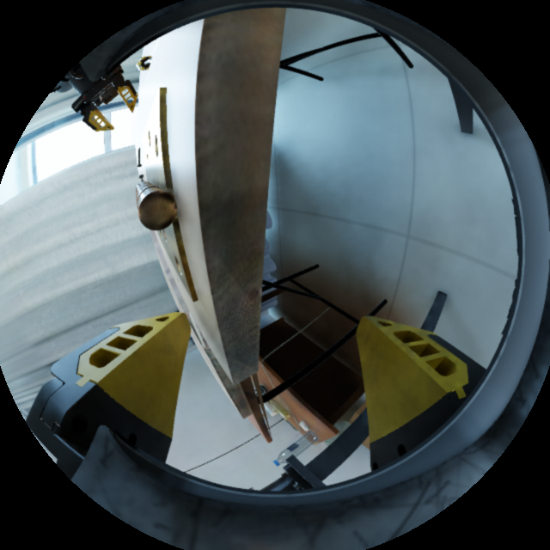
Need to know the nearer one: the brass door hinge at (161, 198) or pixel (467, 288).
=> brass door hinge at (161, 198)
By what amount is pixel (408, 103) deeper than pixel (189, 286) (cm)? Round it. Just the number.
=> 33
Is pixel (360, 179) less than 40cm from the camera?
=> no
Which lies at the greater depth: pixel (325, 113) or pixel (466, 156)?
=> pixel (325, 113)
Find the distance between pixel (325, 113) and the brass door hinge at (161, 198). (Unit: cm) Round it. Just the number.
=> 99
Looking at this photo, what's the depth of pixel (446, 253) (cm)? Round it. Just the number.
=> 52
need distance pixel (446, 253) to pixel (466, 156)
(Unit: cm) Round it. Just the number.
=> 35
